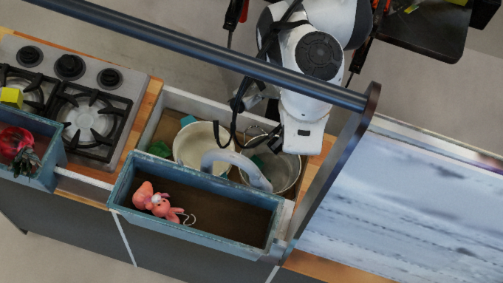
the stove knob located at 74,66 vs the red vegetable located at 15,140 nearer camera:
the red vegetable
gripper opening for the stove knob located at 74,66:
0.048 meters
camera range to the pink plush toy located at 143,202:
0.829 meters
